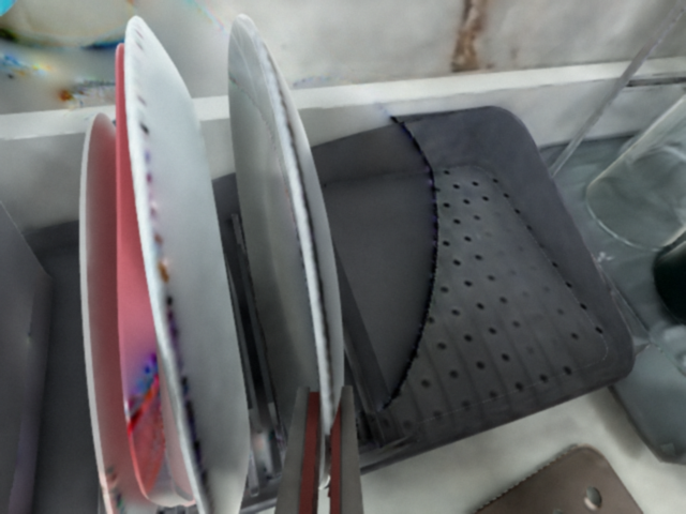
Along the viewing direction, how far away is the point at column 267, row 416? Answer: I'd estimate 0.240 meters.
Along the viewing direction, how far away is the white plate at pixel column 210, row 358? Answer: I'd estimate 0.093 meters.
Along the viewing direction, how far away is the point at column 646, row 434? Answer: I'd estimate 0.255 meters.
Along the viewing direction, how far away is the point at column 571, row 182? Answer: I'd estimate 0.380 meters.
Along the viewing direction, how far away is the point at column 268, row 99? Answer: I'd estimate 0.169 meters.
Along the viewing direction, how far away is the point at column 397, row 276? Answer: I'd estimate 0.278 meters.
